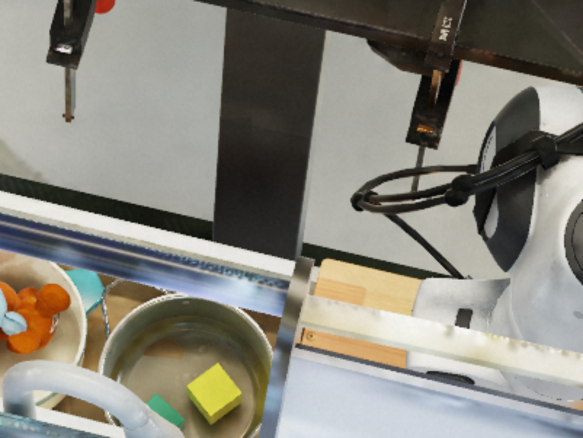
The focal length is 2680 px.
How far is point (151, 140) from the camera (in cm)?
261.9
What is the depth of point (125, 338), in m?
1.991
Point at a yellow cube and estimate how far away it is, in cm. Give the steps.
Pixel: (215, 384)
Opposite edges: (200, 375), (228, 411)
Size in pixels = sqrt((228 - 200)**2 + (411 - 375)**2) = 46 px
Physical size ~ 3.5 cm
Depth = focal length * physical size / size in pixels = 2680 * 3.5 / 46 = 203.9 cm
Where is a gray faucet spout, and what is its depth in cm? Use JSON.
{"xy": [19, 393], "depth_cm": 171.2}
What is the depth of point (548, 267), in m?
1.530
